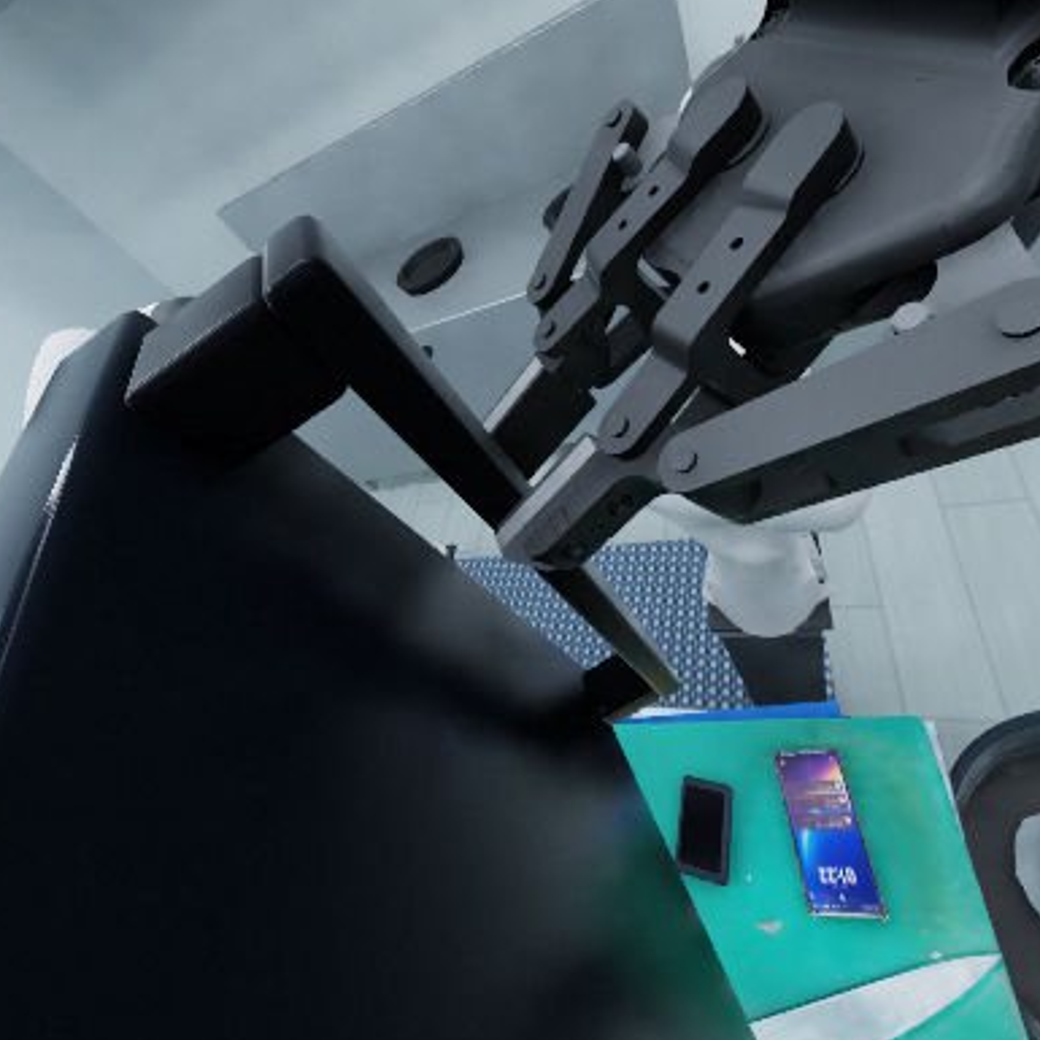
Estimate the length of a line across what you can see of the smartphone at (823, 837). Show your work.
Real span ≈ 7.8 cm
Opposite edges: (794, 846), (861, 826)
Span in the image = √((861 - 794)² + (846 - 826)²) = 70 px
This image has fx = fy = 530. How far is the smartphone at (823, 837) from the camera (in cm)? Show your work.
Depth = focal length · real span / span in the image = 530 · 7.8 / 70 = 59.1 cm
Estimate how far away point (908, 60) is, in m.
0.09
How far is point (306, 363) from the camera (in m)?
0.09
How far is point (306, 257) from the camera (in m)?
0.08
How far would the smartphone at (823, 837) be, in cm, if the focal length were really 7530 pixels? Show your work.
Depth = focal length · real span / span in the image = 7530 · 7.8 / 70 = 839.1 cm
